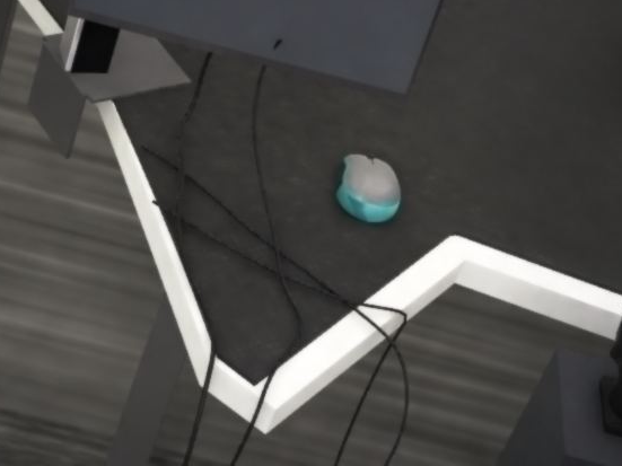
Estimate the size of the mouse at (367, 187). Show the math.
Real span ≈ 6.6 cm
Edges: (336, 182), (400, 193)
Apparent span = √((400 - 336)² + (193 - 182)²) = 65 px
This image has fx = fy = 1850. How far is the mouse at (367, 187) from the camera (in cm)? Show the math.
Distance from the camera = focal length × real span / apparent span = 1850 × 6.6 / 65 = 187.8 cm
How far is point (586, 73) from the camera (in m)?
2.215
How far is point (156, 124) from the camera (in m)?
1.914
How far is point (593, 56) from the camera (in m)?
2.249
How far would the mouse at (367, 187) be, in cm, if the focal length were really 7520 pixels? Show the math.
Distance from the camera = focal length × real span / apparent span = 7520 × 6.6 / 65 = 763.6 cm
